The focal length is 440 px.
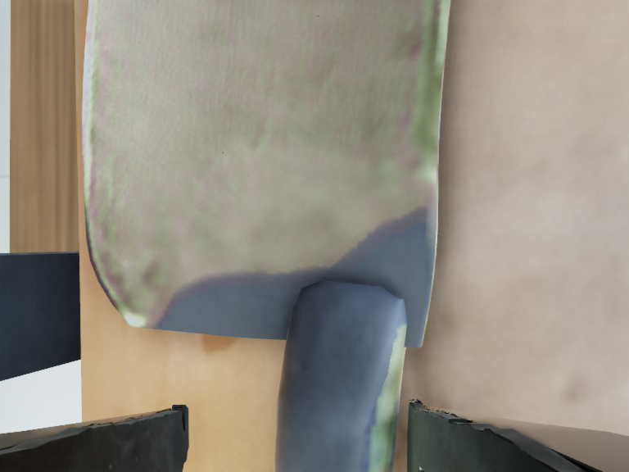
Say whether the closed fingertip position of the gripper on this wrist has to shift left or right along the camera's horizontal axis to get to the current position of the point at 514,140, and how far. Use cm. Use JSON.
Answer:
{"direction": "right", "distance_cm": 4.3}

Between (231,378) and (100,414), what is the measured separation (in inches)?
2.03

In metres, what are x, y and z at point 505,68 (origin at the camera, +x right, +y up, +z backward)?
(0.038, 0.034, -0.088)

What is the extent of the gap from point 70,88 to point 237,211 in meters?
0.490

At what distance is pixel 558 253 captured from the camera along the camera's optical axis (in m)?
0.084

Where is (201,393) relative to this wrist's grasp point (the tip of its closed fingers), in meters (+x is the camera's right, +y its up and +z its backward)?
(-0.027, -0.002, -0.031)

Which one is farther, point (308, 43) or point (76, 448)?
point (308, 43)

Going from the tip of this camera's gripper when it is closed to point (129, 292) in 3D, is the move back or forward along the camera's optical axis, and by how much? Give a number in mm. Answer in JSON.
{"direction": "forward", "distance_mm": 30}

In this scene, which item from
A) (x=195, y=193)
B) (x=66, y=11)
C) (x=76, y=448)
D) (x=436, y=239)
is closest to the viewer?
(x=76, y=448)

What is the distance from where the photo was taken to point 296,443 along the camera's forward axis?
82 millimetres

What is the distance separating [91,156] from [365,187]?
8.6 cm

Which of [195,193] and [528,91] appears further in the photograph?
[195,193]

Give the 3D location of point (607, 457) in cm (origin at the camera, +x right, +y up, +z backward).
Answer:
(2.4, -1.8, -3.6)

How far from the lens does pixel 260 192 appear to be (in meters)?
0.101

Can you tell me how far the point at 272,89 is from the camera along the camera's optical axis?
0.100m

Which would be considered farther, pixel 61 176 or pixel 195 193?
pixel 61 176

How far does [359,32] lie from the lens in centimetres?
9.1

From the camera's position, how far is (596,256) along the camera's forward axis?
81 millimetres

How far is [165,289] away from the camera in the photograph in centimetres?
11.4

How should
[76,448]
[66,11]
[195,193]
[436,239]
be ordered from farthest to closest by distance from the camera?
[66,11] → [195,193] → [436,239] → [76,448]

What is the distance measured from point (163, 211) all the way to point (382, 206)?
0.059 meters

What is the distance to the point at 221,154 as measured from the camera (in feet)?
0.349

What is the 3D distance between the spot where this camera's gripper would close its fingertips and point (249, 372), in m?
0.028

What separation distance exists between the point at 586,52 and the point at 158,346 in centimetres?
12.5

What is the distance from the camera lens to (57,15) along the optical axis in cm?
50.4

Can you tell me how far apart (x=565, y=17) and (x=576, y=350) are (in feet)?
0.207

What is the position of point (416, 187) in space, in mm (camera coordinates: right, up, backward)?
(19, 9, -84)
